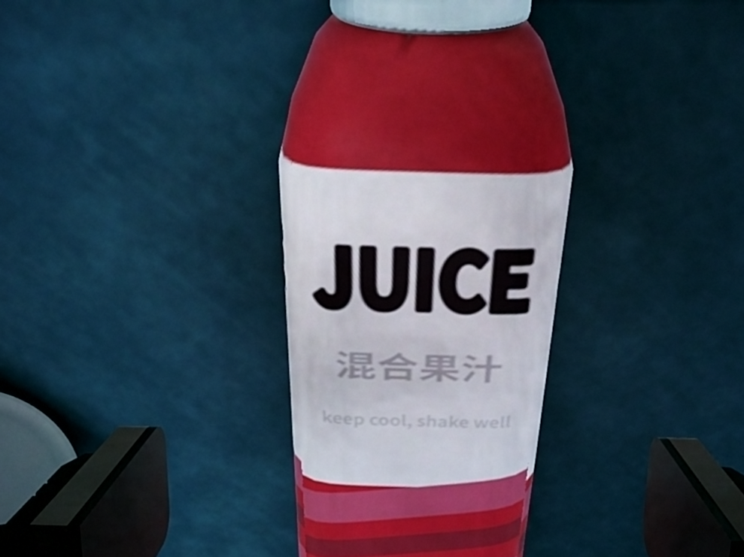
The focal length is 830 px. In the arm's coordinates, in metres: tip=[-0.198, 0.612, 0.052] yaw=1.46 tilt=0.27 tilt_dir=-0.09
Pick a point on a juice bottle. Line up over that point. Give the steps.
Juice bottle: at (399, 372)
Where the gripper would land: (407, 393)
Gap right in the image ≈ -0.002 m
Gap up in the image ≈ 0.005 m
Image right, in the arm's axes = (cos(yaw), sin(yaw)) = (cos(1.46), sin(1.46)) = (0.111, 0.994)
Image up, in the arm's axes = (-sin(yaw), cos(yaw)) = (-0.994, 0.111)
Move = gap right * image right + gap up * image up = -0.002 * (0.111, 0.994) + 0.005 * (-0.994, 0.111) = (-0.005, -0.001) m
Target = tip + move = (-0.198, 0.612) + (-0.005, -0.001) = (-0.203, 0.611) m
Distance to move = sqrt((-0.005)^2 + (-0.001)^2) = 0.005 m
Lined up before moving (within 0.02 m)? 0.005 < 0.02, so yes
